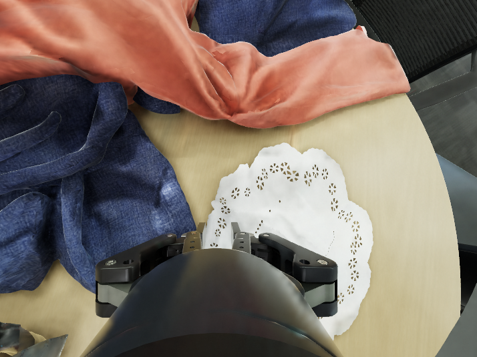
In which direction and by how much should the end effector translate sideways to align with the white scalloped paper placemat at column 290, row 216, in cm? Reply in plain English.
Should be 8.8 cm to the right.
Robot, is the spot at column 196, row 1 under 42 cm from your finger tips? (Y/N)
Y.
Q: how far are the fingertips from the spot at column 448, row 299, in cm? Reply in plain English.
The fingertips are 33.2 cm from the spot at column 448, row 299.
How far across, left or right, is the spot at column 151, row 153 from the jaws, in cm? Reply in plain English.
Close to 8.2 cm to the left.
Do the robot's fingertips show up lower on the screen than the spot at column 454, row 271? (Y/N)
N.
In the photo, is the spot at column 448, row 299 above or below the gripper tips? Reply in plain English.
In the photo, the spot at column 448, row 299 is below the gripper tips.
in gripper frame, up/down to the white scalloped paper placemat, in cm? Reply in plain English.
About 1.2 cm up.
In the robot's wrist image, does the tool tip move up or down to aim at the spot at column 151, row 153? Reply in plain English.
Direction: up.
